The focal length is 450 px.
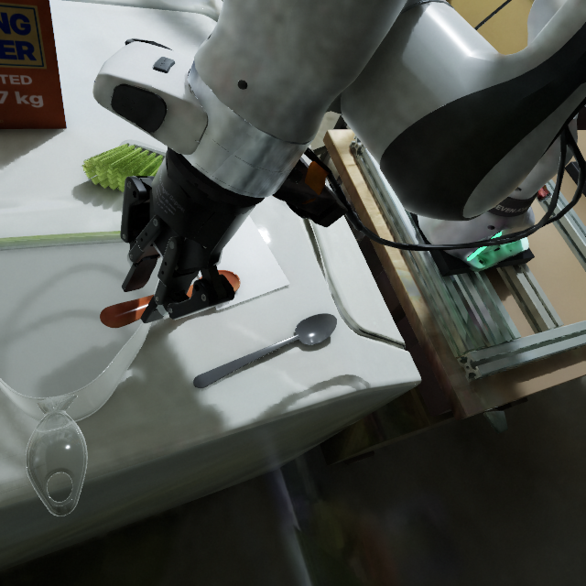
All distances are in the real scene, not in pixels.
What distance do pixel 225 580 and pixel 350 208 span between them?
1112 millimetres

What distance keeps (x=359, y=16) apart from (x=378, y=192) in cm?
64.3

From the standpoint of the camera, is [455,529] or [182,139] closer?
[182,139]

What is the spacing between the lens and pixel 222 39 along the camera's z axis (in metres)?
0.24

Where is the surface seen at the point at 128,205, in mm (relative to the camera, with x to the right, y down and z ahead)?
(-139, -74, 380)

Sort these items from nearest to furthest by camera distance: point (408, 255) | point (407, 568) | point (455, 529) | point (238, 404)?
point (238, 404) < point (408, 255) < point (407, 568) < point (455, 529)

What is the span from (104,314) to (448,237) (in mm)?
552

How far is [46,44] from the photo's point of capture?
0.46m

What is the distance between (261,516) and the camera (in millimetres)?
1235

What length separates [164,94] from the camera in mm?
255

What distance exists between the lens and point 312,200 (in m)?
0.34

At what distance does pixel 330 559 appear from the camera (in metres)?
1.24

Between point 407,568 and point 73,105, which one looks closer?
point 73,105

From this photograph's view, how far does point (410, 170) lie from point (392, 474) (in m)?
1.33

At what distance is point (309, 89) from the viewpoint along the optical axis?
247 millimetres

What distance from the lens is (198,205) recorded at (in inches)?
12.00

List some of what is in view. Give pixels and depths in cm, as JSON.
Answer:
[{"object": "dark grey spoon", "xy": [306, 332], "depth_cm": 51.8}]

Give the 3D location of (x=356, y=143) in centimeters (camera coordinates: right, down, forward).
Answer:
(12.6, -29.6, 88.7)
